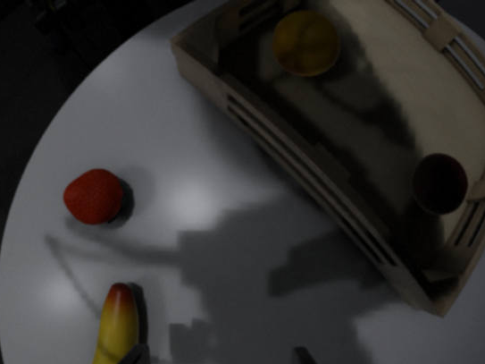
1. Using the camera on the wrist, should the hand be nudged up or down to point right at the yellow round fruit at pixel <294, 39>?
up
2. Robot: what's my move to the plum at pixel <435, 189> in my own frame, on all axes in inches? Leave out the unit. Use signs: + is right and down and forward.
(6.5, -3.8, 1.5)
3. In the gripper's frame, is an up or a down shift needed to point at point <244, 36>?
up
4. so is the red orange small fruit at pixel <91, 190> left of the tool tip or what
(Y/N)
Y
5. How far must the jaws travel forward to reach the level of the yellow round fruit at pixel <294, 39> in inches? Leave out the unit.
1.3
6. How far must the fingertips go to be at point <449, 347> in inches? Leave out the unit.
10.5
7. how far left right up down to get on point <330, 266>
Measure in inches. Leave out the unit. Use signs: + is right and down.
(3.4, -1.4)
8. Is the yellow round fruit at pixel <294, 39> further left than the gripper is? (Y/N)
N
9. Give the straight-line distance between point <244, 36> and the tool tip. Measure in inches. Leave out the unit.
10.4
